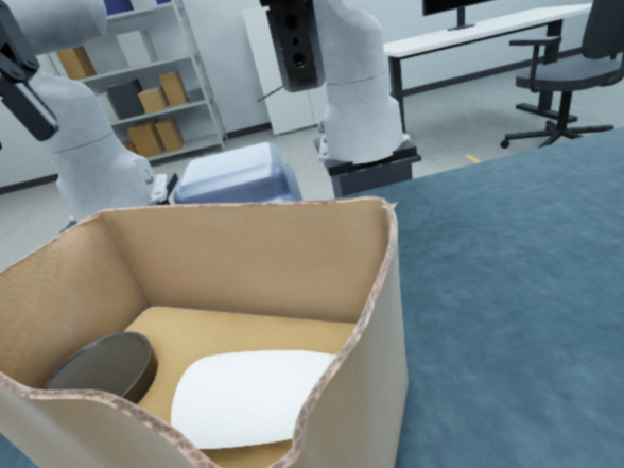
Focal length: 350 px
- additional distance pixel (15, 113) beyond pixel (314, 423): 16.4 cm
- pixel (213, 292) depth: 29.1 cm
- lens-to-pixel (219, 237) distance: 25.7 cm
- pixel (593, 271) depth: 33.0 cm
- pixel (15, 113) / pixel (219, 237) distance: 18.2 cm
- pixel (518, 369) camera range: 26.5 cm
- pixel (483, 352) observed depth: 28.3 cm
